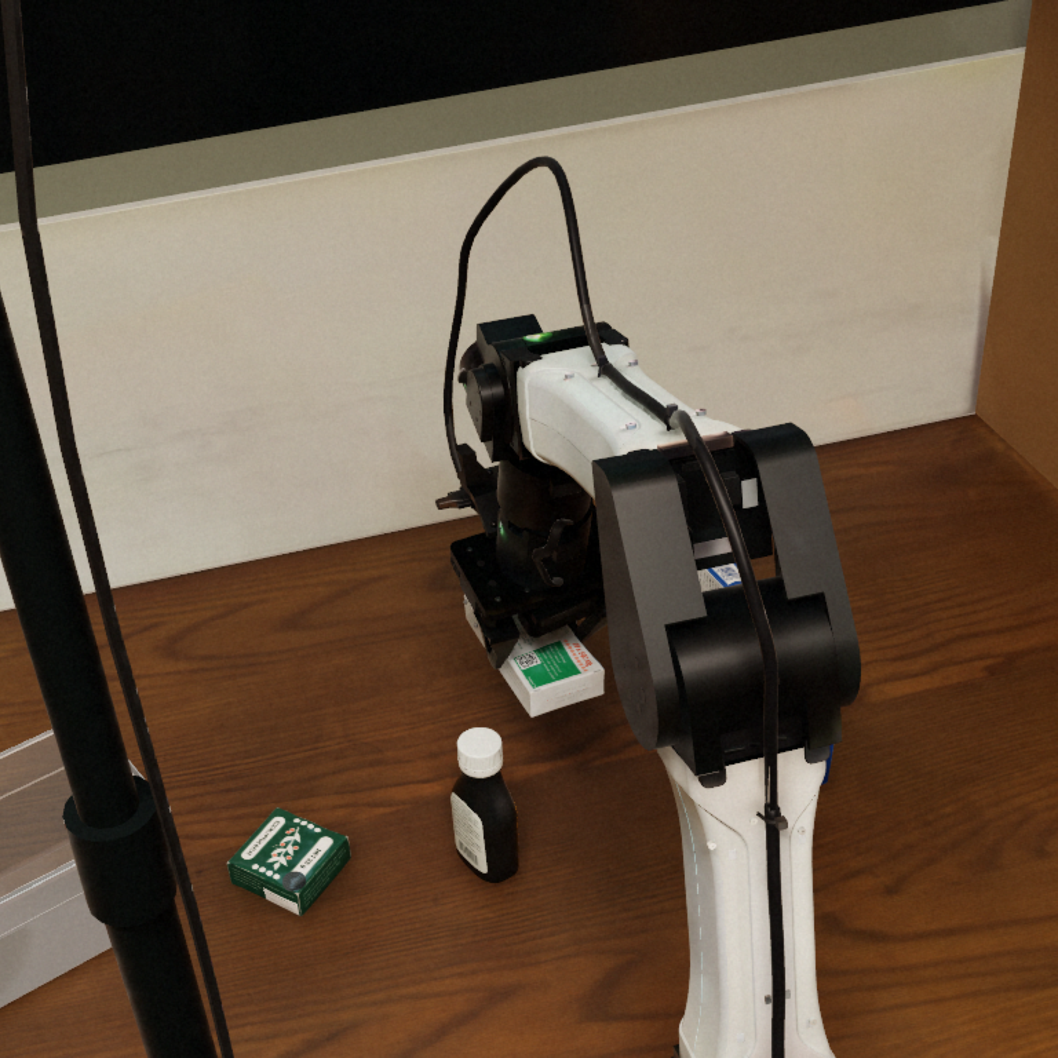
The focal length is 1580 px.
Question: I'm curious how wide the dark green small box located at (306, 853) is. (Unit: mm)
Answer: about 67 mm

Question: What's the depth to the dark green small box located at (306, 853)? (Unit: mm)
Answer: about 1112 mm

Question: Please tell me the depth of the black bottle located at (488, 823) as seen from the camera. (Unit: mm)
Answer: about 1070 mm

